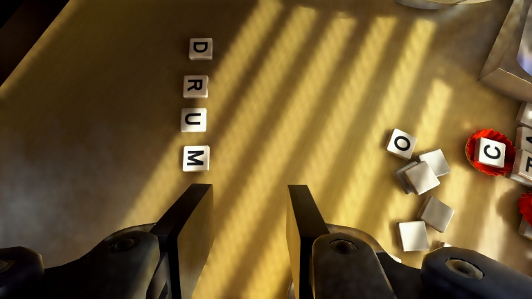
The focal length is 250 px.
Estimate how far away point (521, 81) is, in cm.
18.3
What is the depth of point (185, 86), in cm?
19.6
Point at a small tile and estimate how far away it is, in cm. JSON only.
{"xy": [519, 180], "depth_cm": 17.8}
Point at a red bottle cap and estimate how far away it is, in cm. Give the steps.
Position in the image: (512, 153)
Edge pixels: (467, 143), (514, 160)
Span in the image = √((514 − 467)² + (160 − 143)²) = 50 px
Actual span ≈ 3.5 cm
Distance from the camera = focal length × actual span / span in the image = 250 × 3.5 / 50 = 17.5 cm
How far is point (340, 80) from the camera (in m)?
0.202
